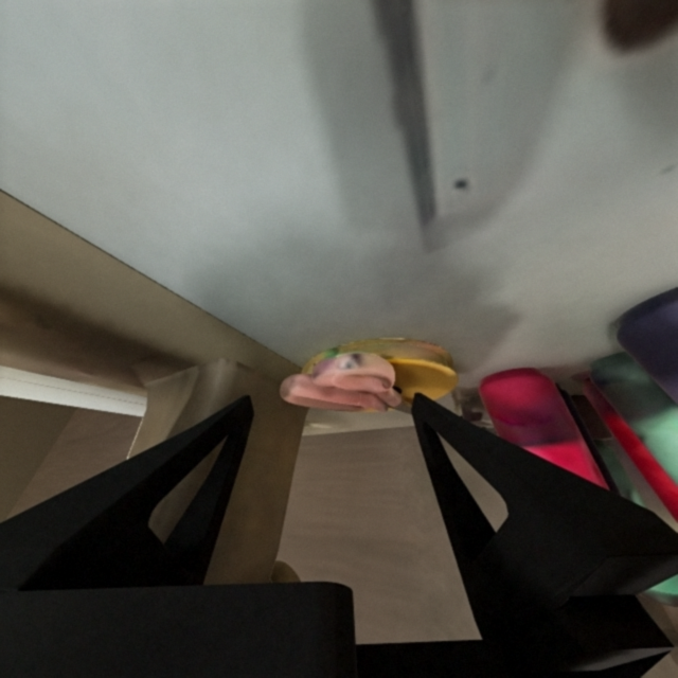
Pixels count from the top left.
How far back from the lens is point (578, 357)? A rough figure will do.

Point (578, 357) sits about 15 centimeters away.

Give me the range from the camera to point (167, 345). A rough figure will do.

It's about 12 centimeters away.

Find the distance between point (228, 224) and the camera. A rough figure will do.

Its depth is about 6 centimeters.

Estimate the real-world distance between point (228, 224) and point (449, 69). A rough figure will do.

Roughly 6 centimeters.

